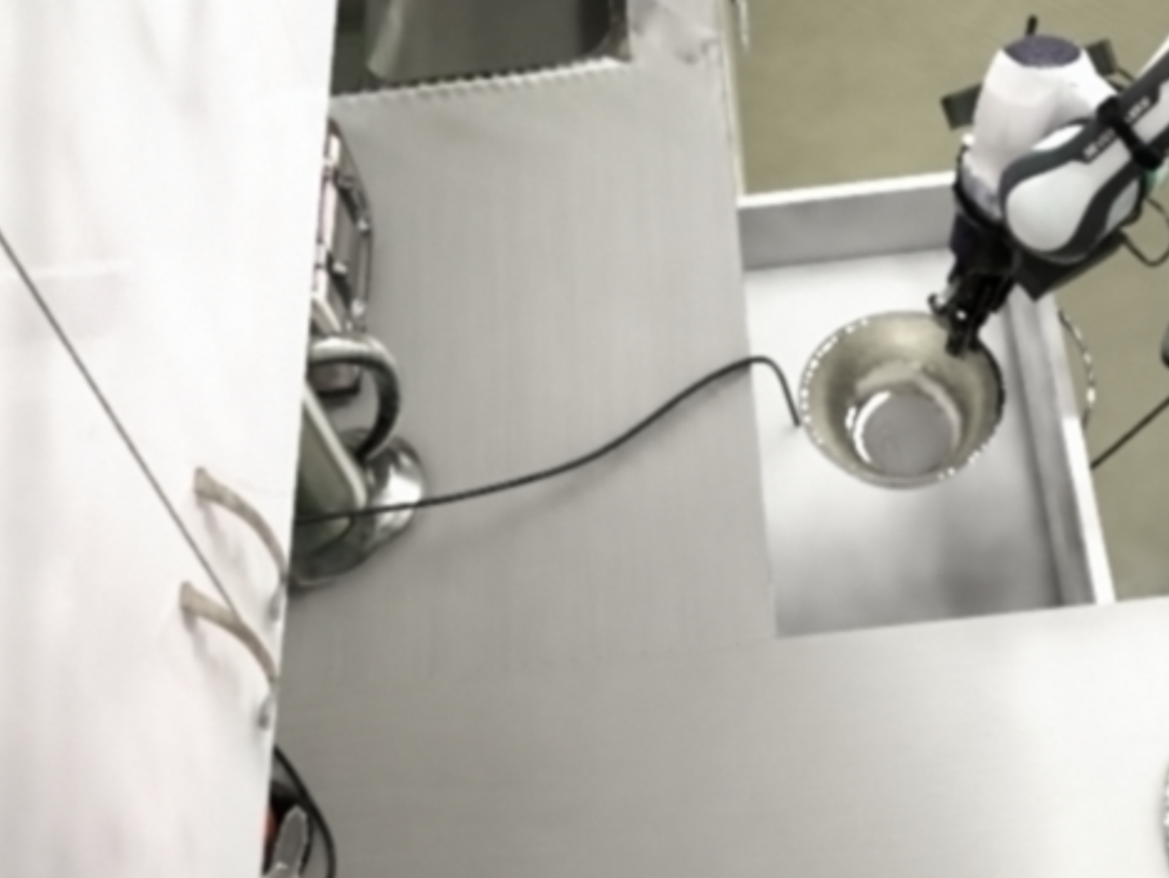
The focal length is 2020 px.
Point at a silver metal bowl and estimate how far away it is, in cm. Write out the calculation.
Position in the image: (936, 421)
Opposite edges: (812, 355), (987, 443)
Apparent size = √((987 − 812)² + (443 − 355)²) = 196 px
Actual size ≈ 19.6 cm
Depth = focal length × actual size ÷ apparent size = 2020 × 19.6 ÷ 196 = 202.0 cm
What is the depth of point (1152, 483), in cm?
304.6
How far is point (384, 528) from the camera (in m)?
2.02
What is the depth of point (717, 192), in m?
2.27
